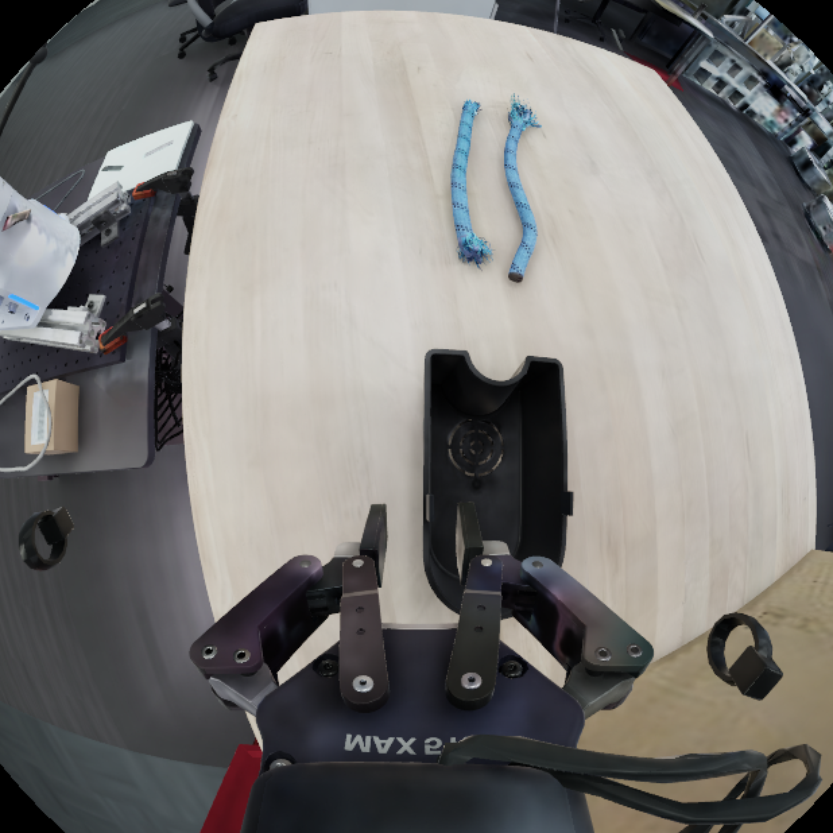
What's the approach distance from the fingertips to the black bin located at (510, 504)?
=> Roughly 9.6 cm.
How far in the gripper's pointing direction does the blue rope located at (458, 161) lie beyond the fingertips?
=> Roughly 21.8 cm.
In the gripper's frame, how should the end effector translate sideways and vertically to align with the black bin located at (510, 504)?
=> 6.8 cm right, 5.0 cm down.
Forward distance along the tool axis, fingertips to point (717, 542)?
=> Roughly 10.4 cm.
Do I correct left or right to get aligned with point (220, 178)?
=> Left.
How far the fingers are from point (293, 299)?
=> Roughly 21.0 cm.
